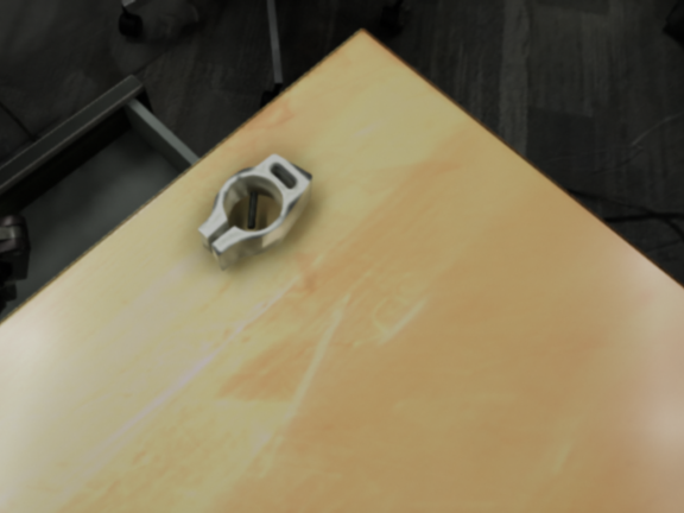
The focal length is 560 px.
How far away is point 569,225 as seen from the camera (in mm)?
270

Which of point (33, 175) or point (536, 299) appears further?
point (33, 175)

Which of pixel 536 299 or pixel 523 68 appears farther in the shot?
pixel 523 68

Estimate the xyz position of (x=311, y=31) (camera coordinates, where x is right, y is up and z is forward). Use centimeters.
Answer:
(-7.7, 56.3, 139.8)

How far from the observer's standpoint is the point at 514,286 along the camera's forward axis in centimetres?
25.6

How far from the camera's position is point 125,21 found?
1279 mm

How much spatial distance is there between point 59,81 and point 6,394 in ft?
4.130

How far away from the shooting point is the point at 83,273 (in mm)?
234

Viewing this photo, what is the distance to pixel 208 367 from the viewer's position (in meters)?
0.227

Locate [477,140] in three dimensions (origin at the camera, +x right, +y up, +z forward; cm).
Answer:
(6.7, 5.7, 28.1)

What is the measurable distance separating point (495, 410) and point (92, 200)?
45.3cm

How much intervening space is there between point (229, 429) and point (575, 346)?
0.151 metres

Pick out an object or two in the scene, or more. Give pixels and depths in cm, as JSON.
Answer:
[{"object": "silver round clamp", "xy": [257, 182], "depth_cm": 24.6}, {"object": "stool", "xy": [274, 52], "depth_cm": 122.3}]

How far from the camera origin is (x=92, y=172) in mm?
552

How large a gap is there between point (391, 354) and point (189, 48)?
128.9cm

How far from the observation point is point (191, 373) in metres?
0.225

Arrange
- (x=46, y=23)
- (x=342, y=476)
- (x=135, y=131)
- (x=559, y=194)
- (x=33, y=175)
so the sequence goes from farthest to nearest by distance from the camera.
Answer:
(x=46, y=23) → (x=135, y=131) → (x=33, y=175) → (x=559, y=194) → (x=342, y=476)

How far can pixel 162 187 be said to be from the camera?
55.6 centimetres
